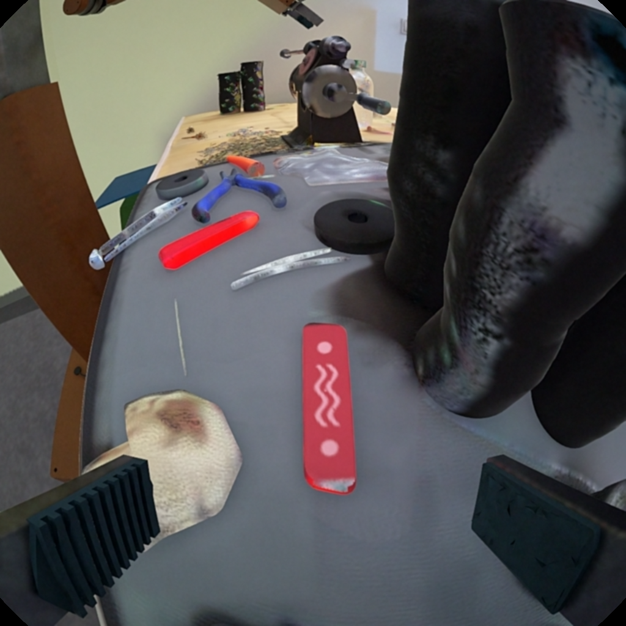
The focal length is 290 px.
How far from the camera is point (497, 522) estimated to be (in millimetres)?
48

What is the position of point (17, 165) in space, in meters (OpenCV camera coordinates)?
(-0.361, -0.180, 0.189)

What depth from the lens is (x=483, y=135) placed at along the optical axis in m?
0.084

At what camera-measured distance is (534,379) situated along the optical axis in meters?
0.088

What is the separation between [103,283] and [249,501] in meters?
0.460

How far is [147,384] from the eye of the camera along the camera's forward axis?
133 millimetres

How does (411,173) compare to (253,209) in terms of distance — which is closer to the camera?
(411,173)

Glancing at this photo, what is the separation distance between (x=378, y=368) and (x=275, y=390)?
5.0 cm

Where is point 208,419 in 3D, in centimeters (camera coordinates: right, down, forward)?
(-4.5, 4.6, 11.4)

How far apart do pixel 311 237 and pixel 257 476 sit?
162mm

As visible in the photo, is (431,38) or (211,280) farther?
(211,280)

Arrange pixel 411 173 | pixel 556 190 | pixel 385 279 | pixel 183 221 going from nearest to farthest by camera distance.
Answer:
pixel 556 190 → pixel 411 173 → pixel 385 279 → pixel 183 221

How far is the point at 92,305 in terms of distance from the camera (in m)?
0.381

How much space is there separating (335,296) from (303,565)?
13.7 cm

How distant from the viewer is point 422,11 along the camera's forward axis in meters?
0.061

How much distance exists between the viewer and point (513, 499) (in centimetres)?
4.5

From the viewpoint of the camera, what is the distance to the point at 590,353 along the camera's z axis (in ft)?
0.254
